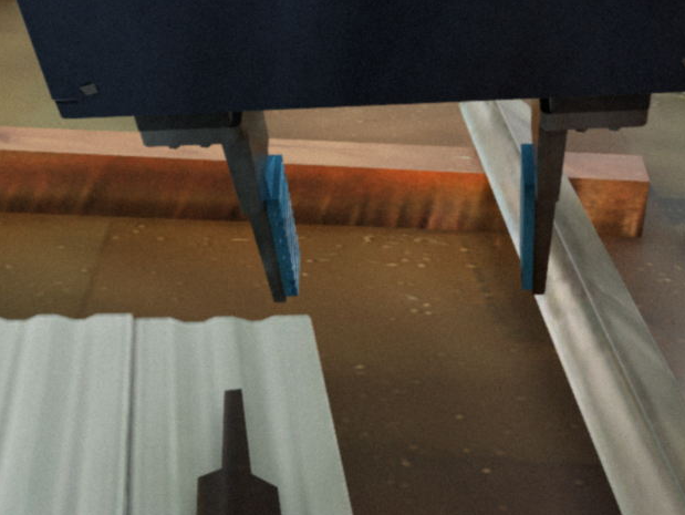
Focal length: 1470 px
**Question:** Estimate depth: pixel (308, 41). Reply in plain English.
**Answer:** Somewhere near 13.1 in.

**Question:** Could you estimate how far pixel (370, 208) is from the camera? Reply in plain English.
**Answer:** Depth: 31.0 in.

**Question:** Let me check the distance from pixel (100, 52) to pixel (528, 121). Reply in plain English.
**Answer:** About 20.7 in apart.

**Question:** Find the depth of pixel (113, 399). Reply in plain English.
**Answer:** About 20.1 in from the camera.

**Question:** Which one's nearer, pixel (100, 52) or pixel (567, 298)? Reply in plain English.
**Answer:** Should be pixel (100, 52).

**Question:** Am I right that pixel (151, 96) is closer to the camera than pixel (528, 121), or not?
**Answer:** yep

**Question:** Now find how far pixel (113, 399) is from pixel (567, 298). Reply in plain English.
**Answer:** Somewhere around 8.1 in.

